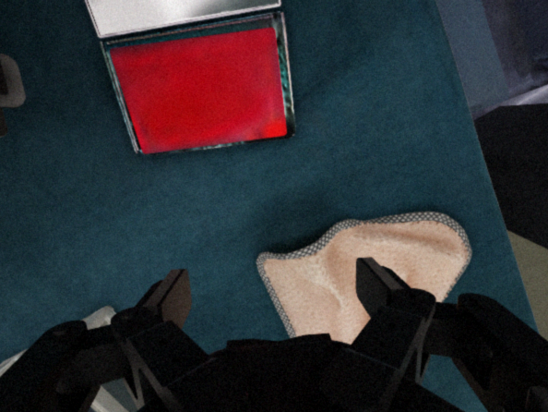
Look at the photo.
required fingertip move to reach the surface at (8, 186) (cm; positive means right and down and forward): -21.9, -3.5, 11.1
the surface at (69, 266) side-to-side offset from the gripper axis (cm; use signs: + is right): -18.6
the surface at (22, 347) L/R of the jaws: left
